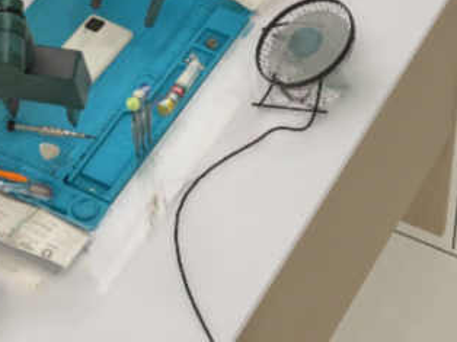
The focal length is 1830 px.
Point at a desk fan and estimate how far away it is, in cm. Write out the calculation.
Position in the image: (316, 53)
Opposite edges: (256, 48), (349, 57)
Size in pixels = √((349 - 256)² + (57 - 48)²) = 93 px
Real size ≈ 13.6 cm
Depth = focal length · real size / size in pixels = 1830 · 13.6 / 93 = 267.6 cm
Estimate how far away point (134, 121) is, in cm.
246.5
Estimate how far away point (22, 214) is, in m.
2.477
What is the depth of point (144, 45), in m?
2.681
